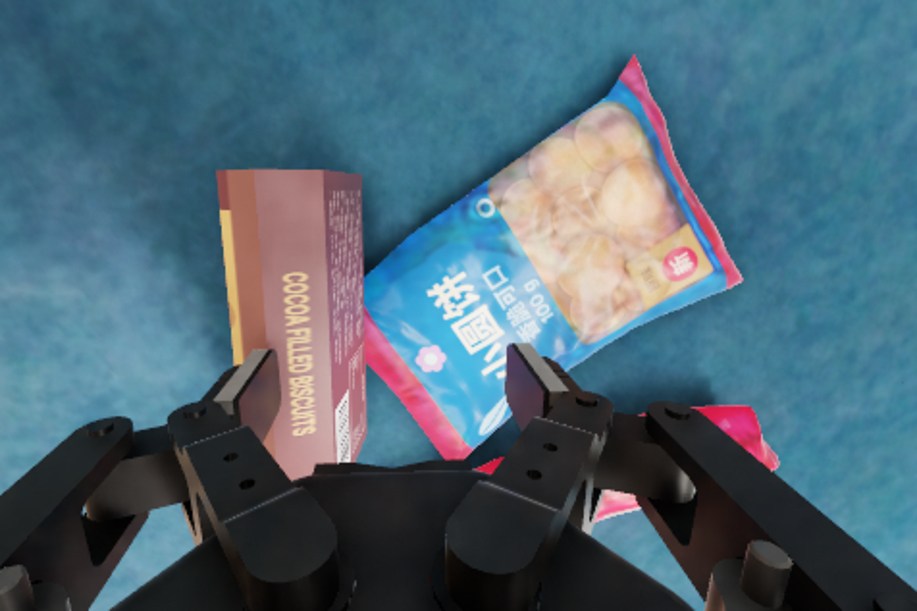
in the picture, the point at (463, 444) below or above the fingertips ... below
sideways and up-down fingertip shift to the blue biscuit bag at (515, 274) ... right by 5.8 centimetres and up by 2.0 centimetres
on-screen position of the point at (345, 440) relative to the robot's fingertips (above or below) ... below
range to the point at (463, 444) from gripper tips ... 10.5 centimetres
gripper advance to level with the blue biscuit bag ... 6.0 centimetres
